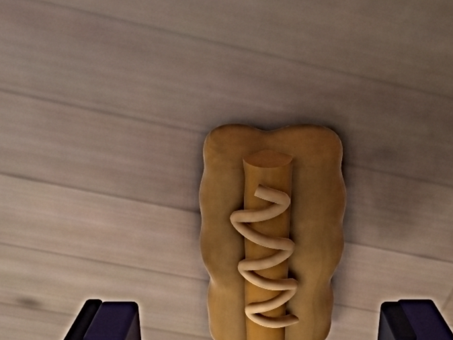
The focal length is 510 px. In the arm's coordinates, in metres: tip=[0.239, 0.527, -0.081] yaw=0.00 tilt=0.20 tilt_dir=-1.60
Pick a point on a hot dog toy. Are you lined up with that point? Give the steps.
Hot dog toy: at (258, 298)
Going straight down, the gripper lands at: (259, 293)
Error right in the picture ≈ 0.000 m
Error up in the picture ≈ -0.003 m
Picture right, in the arm's axes = (cos(yaw), sin(yaw)) = (cos(0.00), sin(0.00)) = (1.000, 0.000)
Picture up, in the arm's axes = (-sin(yaw), cos(yaw)) = (0.000, 1.000)
Move = error right × picture right + error up × picture up = 0.000 × (1.000, 0.000) + (-0.003) × (0.000, 1.000) = (0.000, -0.003) m
Goal = tip + move = (0.239, 0.527) + (0.000, -0.003) = (0.239, 0.524) m
Distance to move = √(0.000² + (-0.003)²) = 0.003 m
Lined up (within 0.02 m)? 0.003 < 0.02, so yes
